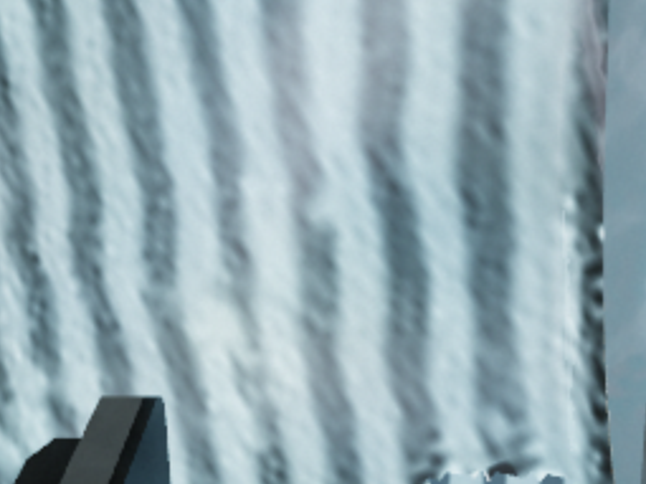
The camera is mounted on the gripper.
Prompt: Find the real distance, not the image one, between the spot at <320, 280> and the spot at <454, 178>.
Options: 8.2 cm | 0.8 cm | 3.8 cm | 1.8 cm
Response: 3.8 cm

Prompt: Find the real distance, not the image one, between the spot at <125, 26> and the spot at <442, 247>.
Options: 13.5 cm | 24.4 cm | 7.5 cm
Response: 7.5 cm

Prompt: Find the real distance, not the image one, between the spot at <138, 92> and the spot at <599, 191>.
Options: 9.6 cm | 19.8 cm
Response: 9.6 cm

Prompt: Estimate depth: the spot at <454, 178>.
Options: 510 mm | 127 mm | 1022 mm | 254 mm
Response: 254 mm

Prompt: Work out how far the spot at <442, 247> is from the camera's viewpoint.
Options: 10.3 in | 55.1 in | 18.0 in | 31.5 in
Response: 10.3 in

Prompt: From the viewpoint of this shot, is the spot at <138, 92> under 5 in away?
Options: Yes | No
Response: No

